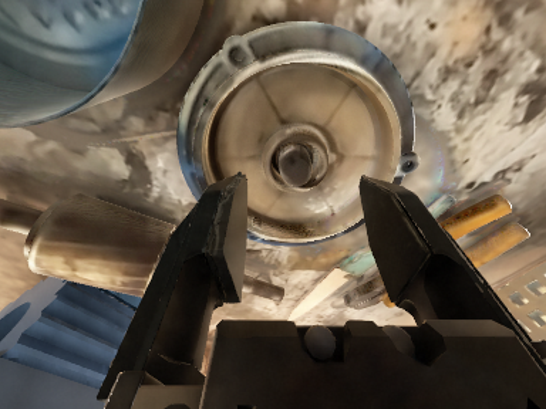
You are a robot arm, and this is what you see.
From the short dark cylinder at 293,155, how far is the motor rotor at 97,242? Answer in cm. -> About 11.0 centimeters, straight-line.
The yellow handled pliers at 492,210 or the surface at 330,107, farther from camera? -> Farther: the yellow handled pliers at 492,210
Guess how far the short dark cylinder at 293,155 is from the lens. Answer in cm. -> I'd estimate 10.5 centimeters.
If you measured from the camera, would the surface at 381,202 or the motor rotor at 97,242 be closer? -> Going with the surface at 381,202.
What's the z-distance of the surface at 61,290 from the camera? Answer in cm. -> It's about 15.1 centimeters away.
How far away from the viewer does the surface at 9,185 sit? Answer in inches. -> The surface at 9,185 sits about 5.6 inches away.
